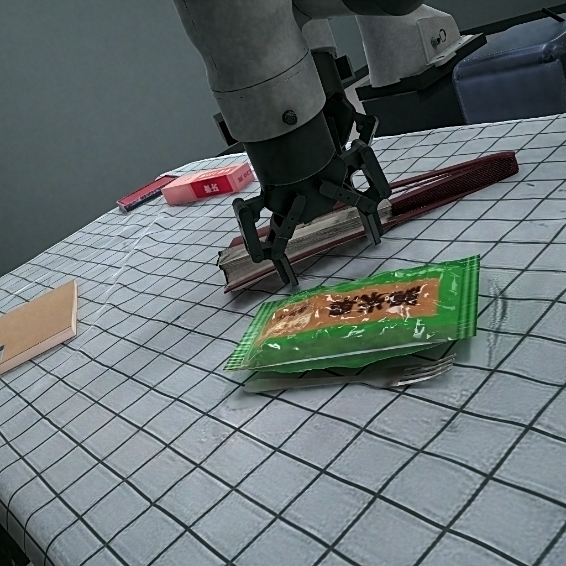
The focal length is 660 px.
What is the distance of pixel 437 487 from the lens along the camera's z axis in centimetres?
35.3

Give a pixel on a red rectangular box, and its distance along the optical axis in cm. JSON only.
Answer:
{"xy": [140, 199], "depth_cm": 129.6}

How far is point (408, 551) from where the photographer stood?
12.85 inches

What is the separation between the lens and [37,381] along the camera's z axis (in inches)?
28.27

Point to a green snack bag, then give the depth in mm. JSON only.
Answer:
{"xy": [448, 290], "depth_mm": 489}

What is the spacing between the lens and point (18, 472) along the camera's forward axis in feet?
1.820

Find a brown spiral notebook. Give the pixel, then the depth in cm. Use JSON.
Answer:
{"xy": [28, 320], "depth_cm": 89.0}

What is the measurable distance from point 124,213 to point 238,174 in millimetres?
338

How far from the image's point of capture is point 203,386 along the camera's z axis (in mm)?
556

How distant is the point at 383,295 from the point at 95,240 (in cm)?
81.8

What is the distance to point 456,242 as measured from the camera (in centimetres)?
59.8

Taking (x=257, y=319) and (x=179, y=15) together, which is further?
(x=257, y=319)

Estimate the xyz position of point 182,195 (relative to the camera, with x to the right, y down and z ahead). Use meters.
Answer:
(-0.177, -0.154, 1.155)

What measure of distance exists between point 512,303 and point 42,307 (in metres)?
0.666

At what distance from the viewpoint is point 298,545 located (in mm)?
358

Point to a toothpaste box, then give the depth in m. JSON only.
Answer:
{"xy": [225, 177], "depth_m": 1.070}

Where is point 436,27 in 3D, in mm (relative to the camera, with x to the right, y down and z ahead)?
(285, -474, 1221)

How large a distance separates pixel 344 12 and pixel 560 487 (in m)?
0.385

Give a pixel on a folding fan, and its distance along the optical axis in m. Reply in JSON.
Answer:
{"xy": [428, 194], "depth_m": 0.680}

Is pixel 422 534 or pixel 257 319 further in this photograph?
pixel 257 319

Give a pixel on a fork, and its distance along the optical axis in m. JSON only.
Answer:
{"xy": [376, 380], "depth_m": 0.460}

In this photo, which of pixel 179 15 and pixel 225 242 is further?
pixel 225 242

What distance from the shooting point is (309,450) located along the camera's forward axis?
42.7 cm
